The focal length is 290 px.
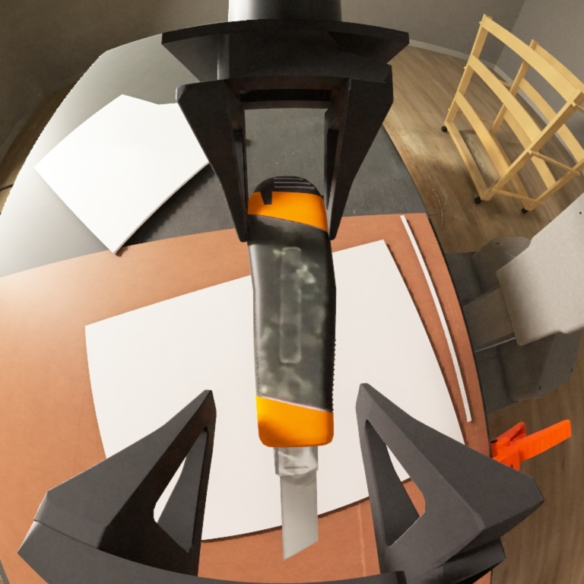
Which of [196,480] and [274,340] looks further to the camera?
[274,340]

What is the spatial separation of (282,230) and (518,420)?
1.28m

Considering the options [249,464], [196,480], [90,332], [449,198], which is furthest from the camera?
[449,198]

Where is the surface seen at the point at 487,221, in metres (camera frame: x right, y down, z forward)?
(0.966, -0.348, 1.163)

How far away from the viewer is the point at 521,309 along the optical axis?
42.9 centimetres

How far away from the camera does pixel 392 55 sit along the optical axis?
9.5 centimetres

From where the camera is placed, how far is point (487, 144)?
1.02 metres

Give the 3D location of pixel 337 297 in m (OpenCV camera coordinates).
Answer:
(0.037, 0.005, 0.233)

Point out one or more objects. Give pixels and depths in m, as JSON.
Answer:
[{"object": "thin white strip", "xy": [442, 318], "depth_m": 0.229}, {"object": "orange spring clamp", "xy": [531, 445], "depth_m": 0.174}, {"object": "large white board", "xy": [120, 138], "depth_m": 0.311}, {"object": "wooden rack", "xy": [525, 135], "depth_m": 1.071}]

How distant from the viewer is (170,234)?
26.2cm

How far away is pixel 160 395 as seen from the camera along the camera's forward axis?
0.20m

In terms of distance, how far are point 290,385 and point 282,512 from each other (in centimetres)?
6.0

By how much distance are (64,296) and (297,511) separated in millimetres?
283

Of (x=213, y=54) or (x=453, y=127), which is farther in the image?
(x=453, y=127)

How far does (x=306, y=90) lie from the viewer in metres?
0.13

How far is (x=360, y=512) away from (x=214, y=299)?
21.0 centimetres

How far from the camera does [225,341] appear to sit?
0.22 metres

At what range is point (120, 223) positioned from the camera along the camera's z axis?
25.5cm
